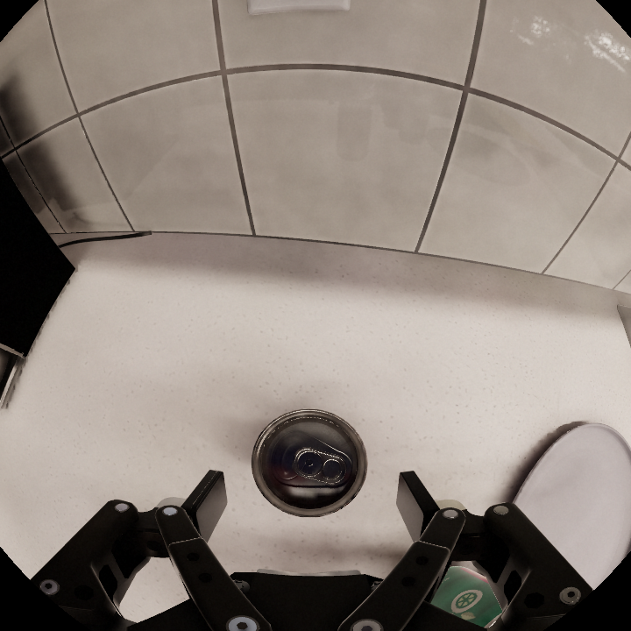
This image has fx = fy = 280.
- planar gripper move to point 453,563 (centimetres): right by 11.7, down by 12.7
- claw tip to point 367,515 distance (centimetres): 10.1
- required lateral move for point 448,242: right
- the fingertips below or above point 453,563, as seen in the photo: above
